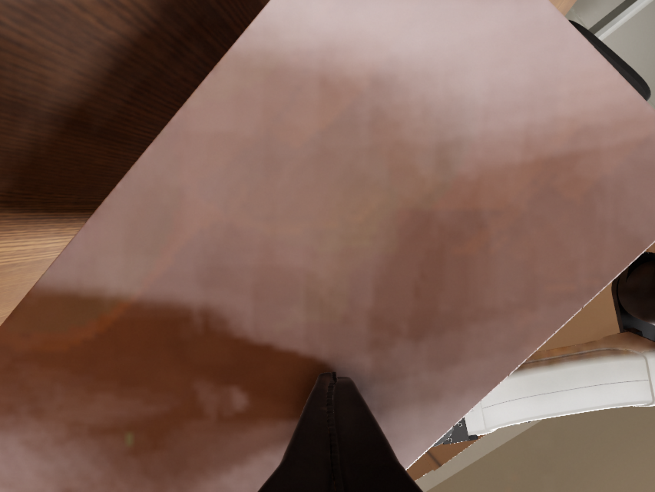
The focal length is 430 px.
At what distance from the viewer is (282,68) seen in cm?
9.1

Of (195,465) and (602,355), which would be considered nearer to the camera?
(195,465)

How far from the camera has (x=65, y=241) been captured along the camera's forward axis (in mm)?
253

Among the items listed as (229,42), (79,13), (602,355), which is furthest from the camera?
(602,355)

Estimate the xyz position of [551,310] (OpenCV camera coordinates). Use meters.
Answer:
(0.049, 0.014, 0.095)

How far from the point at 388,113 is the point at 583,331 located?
1017mm

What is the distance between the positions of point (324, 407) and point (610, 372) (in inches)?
15.83

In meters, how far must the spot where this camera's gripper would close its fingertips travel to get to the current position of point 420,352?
0.022

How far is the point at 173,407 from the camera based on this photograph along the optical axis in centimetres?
10.4

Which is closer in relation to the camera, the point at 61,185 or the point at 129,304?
the point at 129,304

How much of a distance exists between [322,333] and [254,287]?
1.9 cm

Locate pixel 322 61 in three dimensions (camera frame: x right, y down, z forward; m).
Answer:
(-0.001, -0.038, 0.090)

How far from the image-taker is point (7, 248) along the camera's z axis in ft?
0.717

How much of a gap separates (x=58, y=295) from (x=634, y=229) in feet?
0.422

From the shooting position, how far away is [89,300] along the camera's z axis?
0.101 m

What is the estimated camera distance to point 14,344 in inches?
4.08

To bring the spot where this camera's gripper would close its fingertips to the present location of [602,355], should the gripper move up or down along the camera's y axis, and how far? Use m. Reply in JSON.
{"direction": "down", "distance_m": 0.064}

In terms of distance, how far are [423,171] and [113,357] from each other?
0.271 ft

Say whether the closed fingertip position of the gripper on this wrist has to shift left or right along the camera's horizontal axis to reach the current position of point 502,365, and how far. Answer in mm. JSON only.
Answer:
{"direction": "right", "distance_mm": 38}

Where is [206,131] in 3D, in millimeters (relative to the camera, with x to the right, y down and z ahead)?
(-26, -24, 93)

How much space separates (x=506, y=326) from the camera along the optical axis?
9.6cm

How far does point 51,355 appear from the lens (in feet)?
0.339

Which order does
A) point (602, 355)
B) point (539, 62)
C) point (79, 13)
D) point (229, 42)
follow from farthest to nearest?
point (602, 355), point (229, 42), point (79, 13), point (539, 62)

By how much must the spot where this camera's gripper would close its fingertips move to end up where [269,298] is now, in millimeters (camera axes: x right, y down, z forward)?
(-15, -22, 1)

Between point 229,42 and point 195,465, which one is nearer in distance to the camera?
point 195,465

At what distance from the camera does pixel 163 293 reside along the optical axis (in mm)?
99

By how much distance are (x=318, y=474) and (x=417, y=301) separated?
0.155ft
